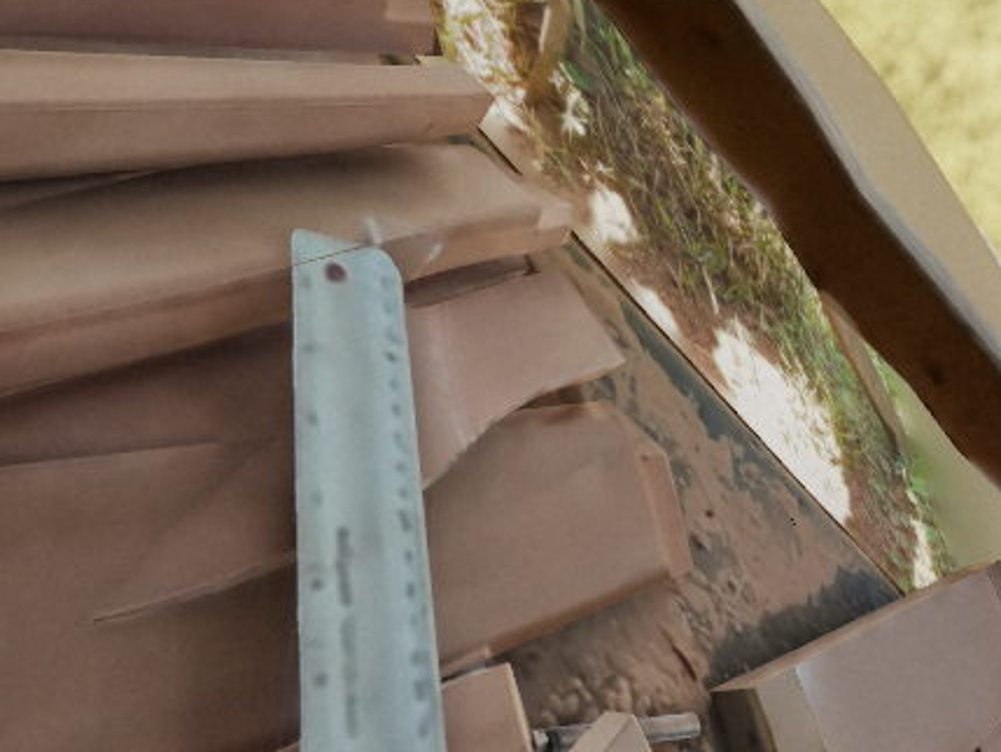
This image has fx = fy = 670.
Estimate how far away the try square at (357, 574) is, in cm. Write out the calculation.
Physical size: about 3.7 cm
Opposite edges: (296, 577), (429, 572)
Size in the image = sqrt((429 - 296)^2 + (577 - 572)^2) = 133 px
Distance = focal length * physical size / size in the image = 670 * 3.7 / 133 = 18.6 cm
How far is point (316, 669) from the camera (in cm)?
17.2
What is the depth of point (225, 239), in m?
0.211
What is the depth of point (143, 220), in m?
0.203
